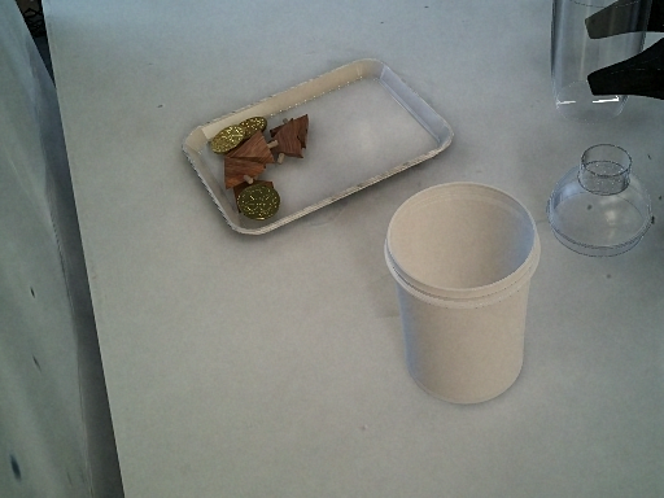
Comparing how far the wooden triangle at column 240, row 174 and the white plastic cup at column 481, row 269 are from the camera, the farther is the wooden triangle.
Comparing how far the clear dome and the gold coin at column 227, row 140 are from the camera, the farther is the gold coin.
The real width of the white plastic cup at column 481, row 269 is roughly 9.1 centimetres.
